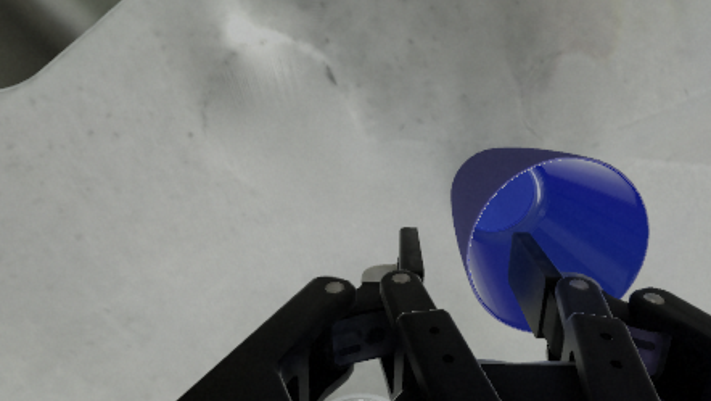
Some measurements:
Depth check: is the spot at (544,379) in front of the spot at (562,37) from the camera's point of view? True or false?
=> True.
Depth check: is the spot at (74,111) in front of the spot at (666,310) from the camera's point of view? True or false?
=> False.
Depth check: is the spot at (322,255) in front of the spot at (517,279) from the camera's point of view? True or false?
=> False.
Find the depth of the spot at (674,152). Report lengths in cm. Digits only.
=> 24.3
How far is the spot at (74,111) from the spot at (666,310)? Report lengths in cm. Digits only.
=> 25.5
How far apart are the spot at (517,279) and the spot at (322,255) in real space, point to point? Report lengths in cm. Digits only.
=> 12.3
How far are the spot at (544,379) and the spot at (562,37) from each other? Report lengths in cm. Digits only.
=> 19.2
